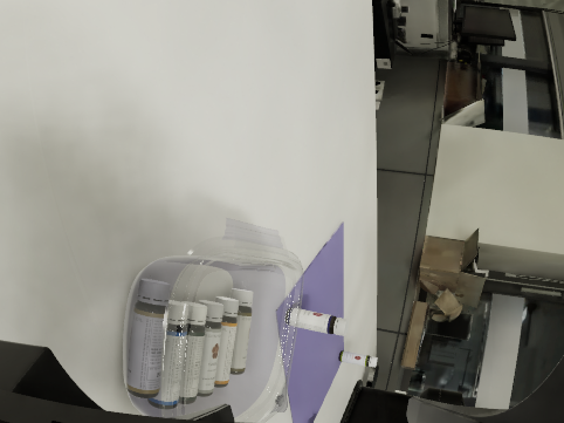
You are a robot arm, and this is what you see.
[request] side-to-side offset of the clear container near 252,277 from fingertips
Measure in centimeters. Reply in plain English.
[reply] Centering the tool tip on the clear container near 252,277 calls for a sideways translation of 4.5 centimeters to the left.
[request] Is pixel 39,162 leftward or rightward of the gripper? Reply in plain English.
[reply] To center on pixel 39,162, the arm must translate left.
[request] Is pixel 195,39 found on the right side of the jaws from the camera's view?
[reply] No.
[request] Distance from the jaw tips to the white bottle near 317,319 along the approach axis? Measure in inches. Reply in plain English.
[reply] The fingertips would draw even with the white bottle near 317,319 after a forward move of 10.9 inches.
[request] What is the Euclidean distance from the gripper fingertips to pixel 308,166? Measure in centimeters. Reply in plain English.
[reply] The distance from the fingertips to pixel 308,166 is 38.2 centimeters.
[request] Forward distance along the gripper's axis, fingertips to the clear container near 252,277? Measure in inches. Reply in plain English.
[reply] The fingertips would draw even with the clear container near 252,277 after a forward move of 5.1 inches.
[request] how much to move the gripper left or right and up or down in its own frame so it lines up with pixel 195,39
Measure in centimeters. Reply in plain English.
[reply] Aligning the claw with pixel 195,39 in the gripper frame takes 8.6 centimeters to the left and 15.9 centimeters up.
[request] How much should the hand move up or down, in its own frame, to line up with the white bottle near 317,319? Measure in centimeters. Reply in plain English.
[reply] In the end effector's frame, the vertical correction needed to align with the white bottle near 317,319 is 15.8 centimeters down.
